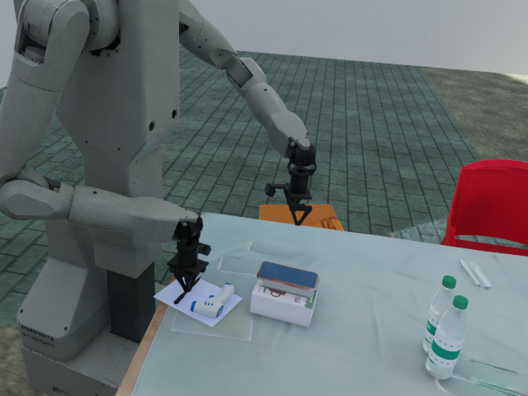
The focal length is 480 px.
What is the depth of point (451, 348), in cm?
113.3
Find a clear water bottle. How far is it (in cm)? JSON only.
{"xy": [445, 364], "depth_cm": 115.6}
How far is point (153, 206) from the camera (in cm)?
126.2
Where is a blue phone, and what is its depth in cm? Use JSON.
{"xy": [292, 273], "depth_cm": 137.2}
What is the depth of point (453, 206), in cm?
213.6
